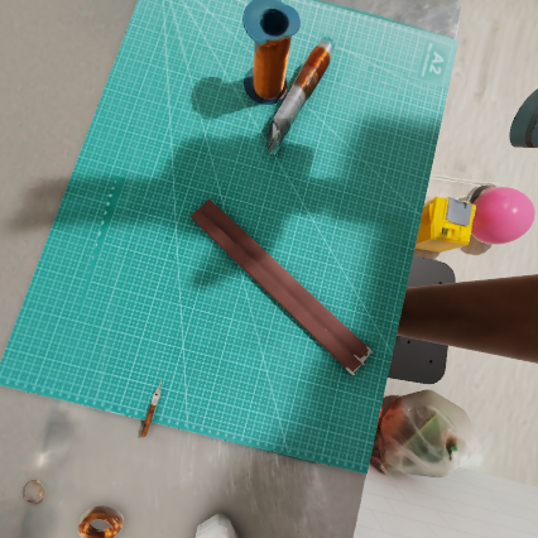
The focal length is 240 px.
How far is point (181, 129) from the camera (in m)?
0.311
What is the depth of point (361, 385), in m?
0.294
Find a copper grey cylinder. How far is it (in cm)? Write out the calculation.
Pixel: (317, 65)
Edge pixels: (267, 150), (331, 37)
Size in pixels = sqrt((331 - 267)^2 + (150 - 37)^2) = 130 px
Real size: about 17.2 cm
Depth = focal length * real size / size in pixels = 240 * 17.2 / 130 = 31.8 cm
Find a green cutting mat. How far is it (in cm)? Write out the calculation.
Pixel: (107, 350)
Edge pixels: (73, 170), (414, 253)
Size in pixels = sqrt((414 - 73)^2 + (253 - 170)^2) = 351 px
Real size: about 45.0 cm
Depth = focal length * real size / size in pixels = 240 * 45.0 / 351 = 30.8 cm
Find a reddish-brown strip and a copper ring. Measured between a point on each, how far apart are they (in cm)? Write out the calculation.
Reddish-brown strip: at (307, 303), depth: about 29.4 cm
Copper ring: at (86, 536), depth: about 25.4 cm
Offset in the image plane: about 34.6 cm
Depth offset = 29.4 - 25.4 = 4.0 cm
Distance = sqrt(offset in the image plane^2 + depth offset^2) = sqrt(34.6^2 + 4.0^2) = 34.8 cm
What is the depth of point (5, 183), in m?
0.295
